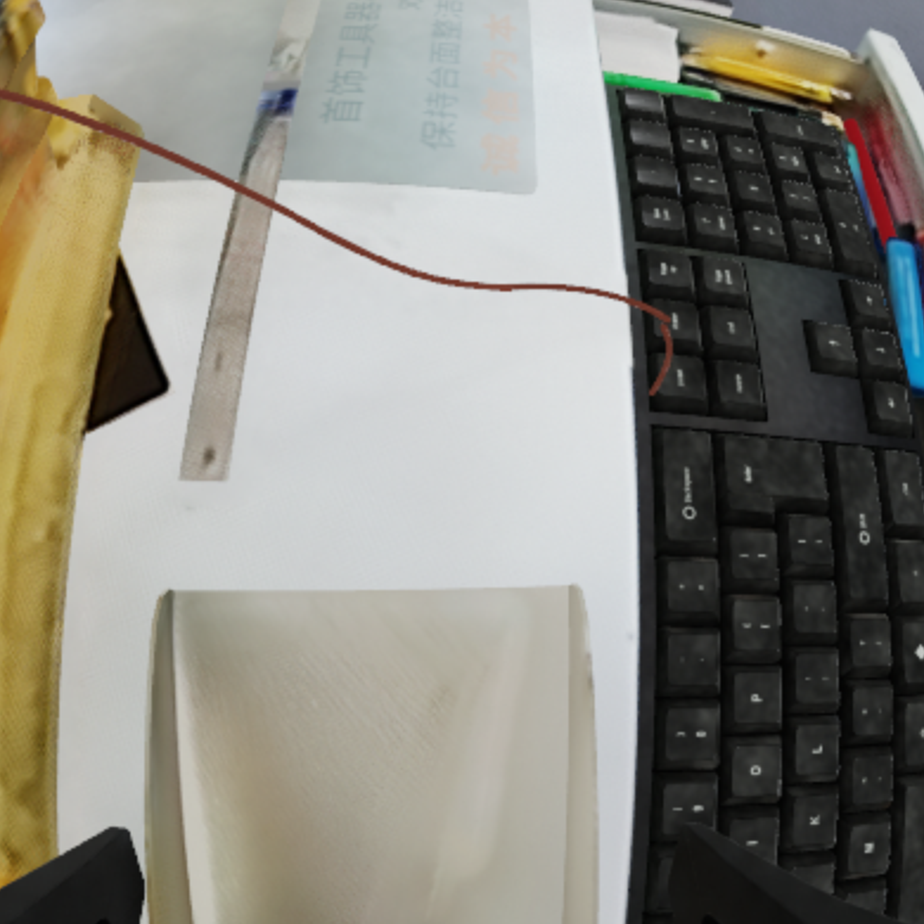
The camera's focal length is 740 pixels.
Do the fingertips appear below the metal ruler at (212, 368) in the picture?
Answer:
Yes.
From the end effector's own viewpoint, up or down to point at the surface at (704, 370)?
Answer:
Up.
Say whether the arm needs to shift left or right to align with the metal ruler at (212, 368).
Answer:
Left.
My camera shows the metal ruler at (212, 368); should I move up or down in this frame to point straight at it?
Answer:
Up.
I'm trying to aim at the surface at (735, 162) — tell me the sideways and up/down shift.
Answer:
Right by 119 millimetres, up by 134 millimetres.
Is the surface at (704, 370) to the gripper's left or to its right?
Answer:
Right.
